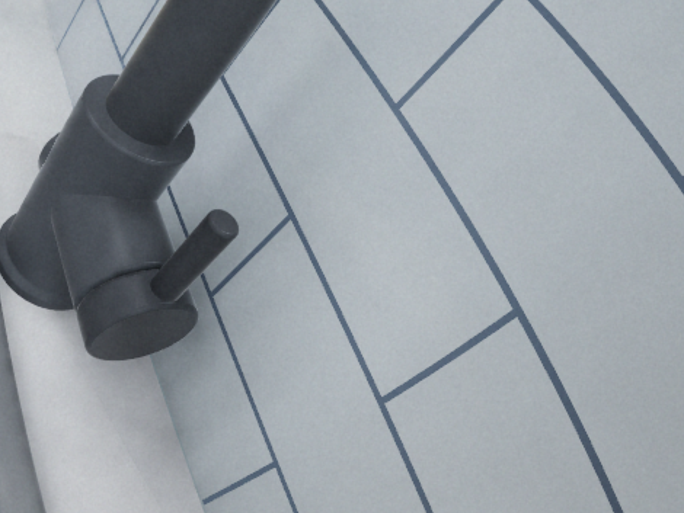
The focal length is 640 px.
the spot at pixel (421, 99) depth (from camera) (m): 0.13
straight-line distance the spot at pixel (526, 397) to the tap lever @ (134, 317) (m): 0.08
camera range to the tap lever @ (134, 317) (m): 0.14
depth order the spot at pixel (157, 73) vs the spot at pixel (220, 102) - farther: spot at pixel (220, 102)
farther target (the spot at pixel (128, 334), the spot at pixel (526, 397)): spot at pixel (128, 334)
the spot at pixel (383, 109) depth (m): 0.14
